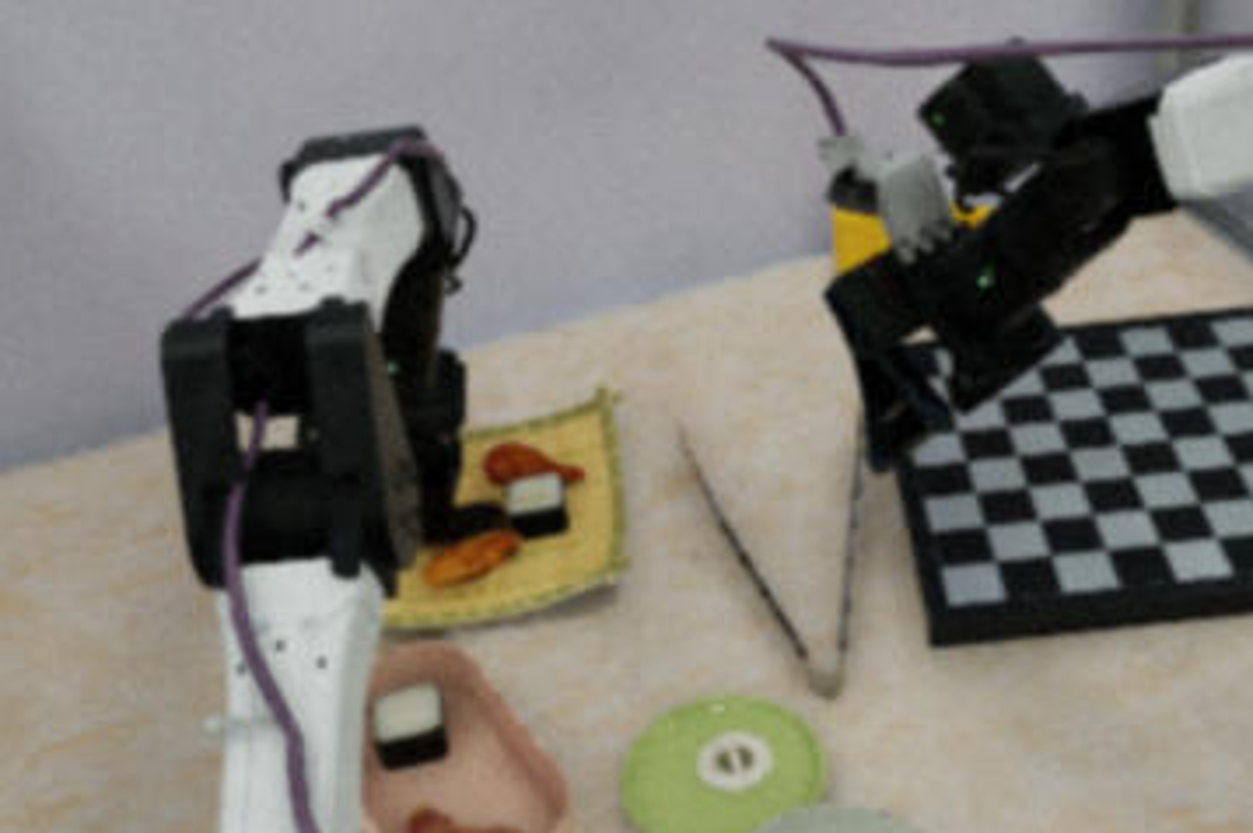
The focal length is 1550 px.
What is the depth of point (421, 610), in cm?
101.7
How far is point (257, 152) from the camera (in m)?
1.19
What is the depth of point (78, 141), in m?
1.13
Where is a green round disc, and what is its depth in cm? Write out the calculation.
Pixel: (694, 771)
Endpoints: (634, 825), (804, 719)
Apparent size = √((804 − 634)² + (825 − 719)²) = 200 px
Actual size ≈ 11.7 cm
Distance from the camera = focal length × actual size ÷ apparent size = 1550 × 11.7 ÷ 200 = 90.7 cm
